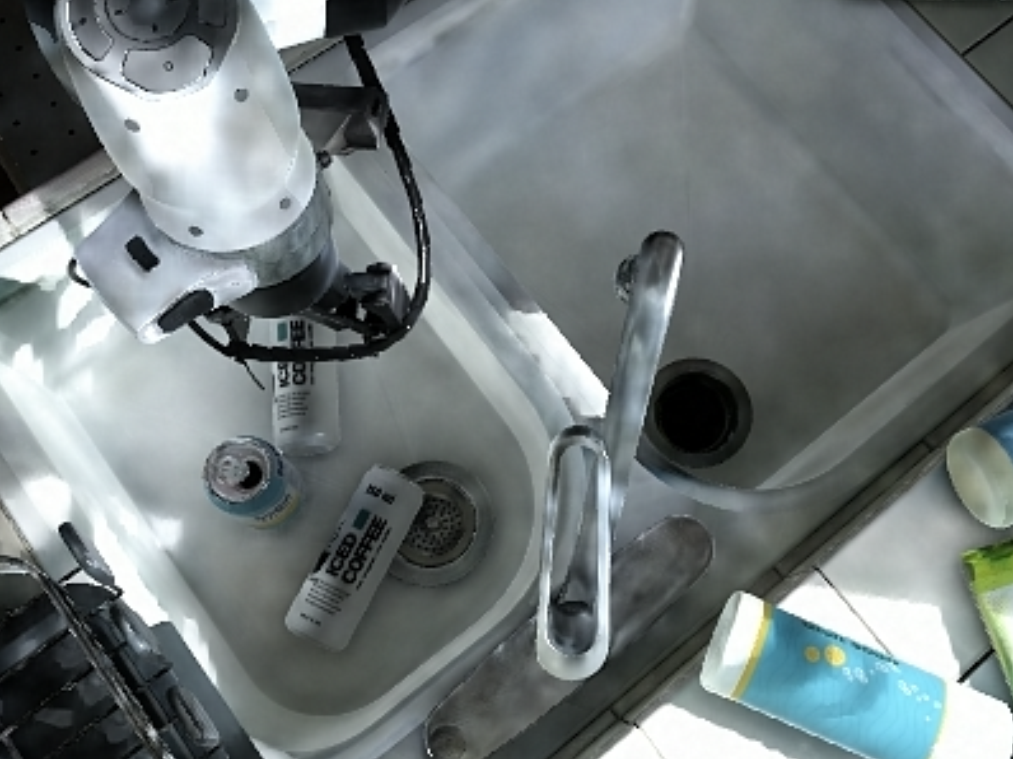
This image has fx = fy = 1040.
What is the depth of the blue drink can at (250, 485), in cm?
80.9
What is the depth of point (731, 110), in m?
1.170
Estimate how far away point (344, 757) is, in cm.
71.4
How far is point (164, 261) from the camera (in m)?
0.530
